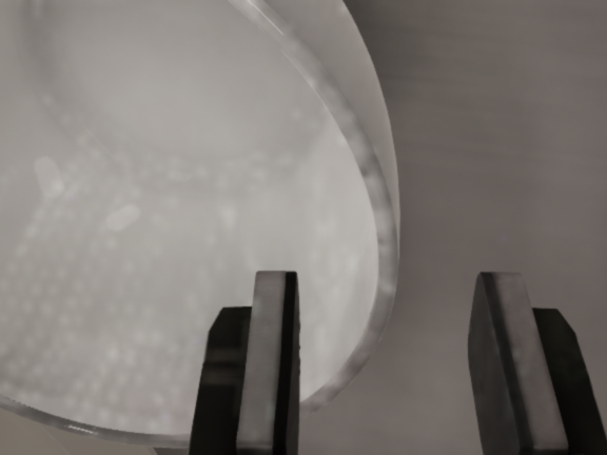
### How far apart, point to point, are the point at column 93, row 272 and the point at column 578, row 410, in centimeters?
I'd say 14.4 cm.

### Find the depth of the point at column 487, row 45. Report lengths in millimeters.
I'd say 203 mm.

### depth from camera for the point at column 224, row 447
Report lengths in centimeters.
I'd say 11.7 cm.

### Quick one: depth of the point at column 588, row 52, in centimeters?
Its depth is about 19.8 cm.

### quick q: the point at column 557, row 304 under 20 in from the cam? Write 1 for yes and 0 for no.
1

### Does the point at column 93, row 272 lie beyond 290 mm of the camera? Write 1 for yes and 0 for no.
0

